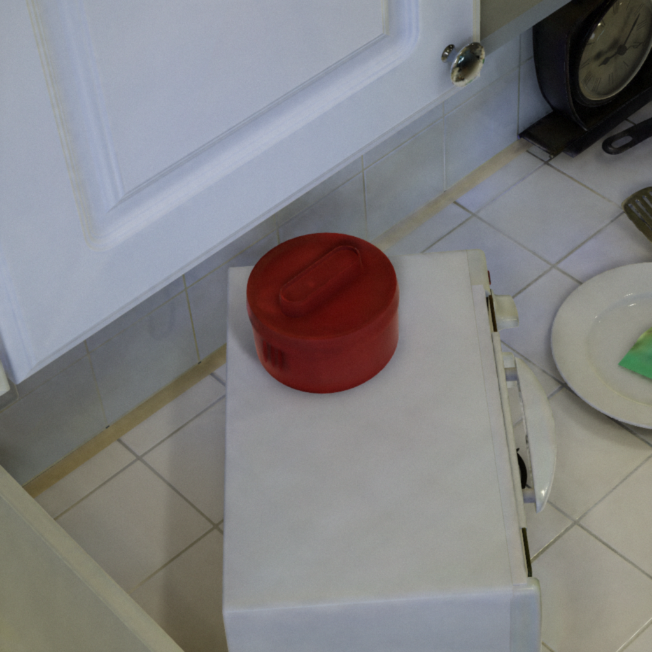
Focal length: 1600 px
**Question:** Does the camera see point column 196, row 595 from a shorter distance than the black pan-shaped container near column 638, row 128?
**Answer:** Yes.

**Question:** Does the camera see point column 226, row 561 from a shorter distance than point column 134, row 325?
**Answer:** Yes.

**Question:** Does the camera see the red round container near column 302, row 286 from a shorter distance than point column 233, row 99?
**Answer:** No.

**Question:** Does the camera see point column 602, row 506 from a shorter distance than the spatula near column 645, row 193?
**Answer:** Yes.

